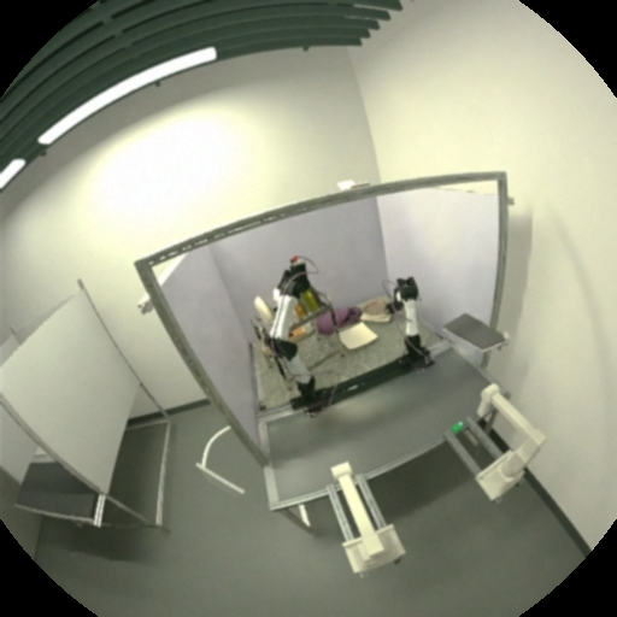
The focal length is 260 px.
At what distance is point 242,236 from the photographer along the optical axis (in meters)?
1.585

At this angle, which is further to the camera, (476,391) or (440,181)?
(476,391)

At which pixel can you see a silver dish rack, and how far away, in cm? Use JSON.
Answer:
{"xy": [301, 323], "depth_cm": 128.8}

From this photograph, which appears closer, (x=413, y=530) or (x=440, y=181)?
(x=440, y=181)

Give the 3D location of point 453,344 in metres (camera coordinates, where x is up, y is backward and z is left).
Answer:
(-0.210, -1.344, -0.858)

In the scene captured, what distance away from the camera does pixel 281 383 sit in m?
1.443

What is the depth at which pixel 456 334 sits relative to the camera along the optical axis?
3.108ft

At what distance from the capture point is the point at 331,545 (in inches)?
43.17

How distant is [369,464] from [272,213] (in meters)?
0.974

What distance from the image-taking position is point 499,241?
800 mm

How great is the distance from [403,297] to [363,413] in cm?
59.9

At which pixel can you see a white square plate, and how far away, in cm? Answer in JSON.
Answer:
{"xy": [358, 331], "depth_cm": 168.2}

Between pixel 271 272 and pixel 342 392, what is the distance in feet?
3.048

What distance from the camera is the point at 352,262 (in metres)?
1.844

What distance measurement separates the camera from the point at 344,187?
671mm

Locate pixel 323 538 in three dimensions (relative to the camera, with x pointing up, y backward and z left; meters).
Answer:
(-1.431, -1.151, -0.094)

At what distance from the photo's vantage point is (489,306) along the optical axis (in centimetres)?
100.1

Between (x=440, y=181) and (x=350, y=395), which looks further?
(x=350, y=395)

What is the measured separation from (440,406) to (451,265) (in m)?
0.714
